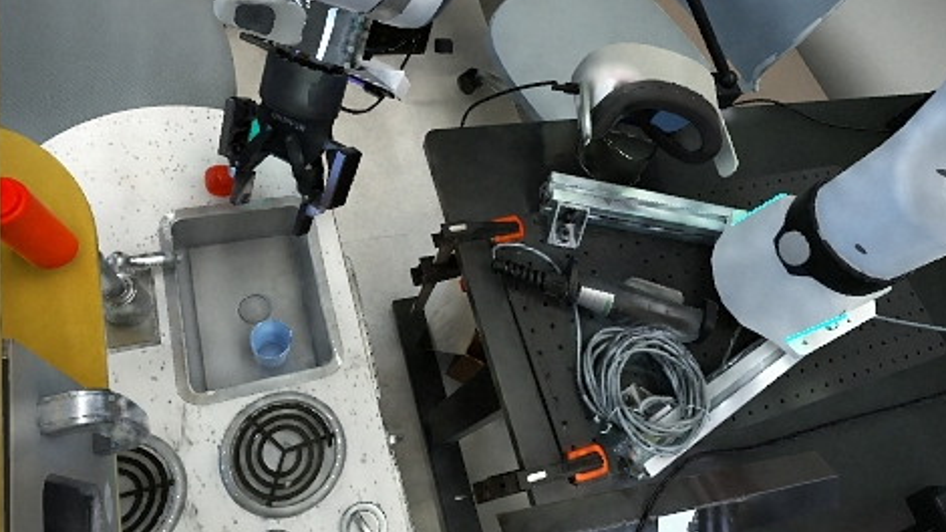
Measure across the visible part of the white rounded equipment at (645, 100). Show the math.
Actual span ≈ 18.4 cm
Opposite edges: (565, 82), (722, 119)
Apparent span = √((722 - 565)² + (119 - 82)²) = 161 px
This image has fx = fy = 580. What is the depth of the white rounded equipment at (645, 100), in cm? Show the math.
Depth = focal length · actual span / apparent span = 580 · 18.4 / 161 = 66.3 cm
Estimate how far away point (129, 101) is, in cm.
87.2
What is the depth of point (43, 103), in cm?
83.7
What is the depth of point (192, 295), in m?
0.753
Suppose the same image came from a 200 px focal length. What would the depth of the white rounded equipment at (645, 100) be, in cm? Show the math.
Depth = focal length · actual span / apparent span = 200 · 18.4 / 161 = 22.9 cm
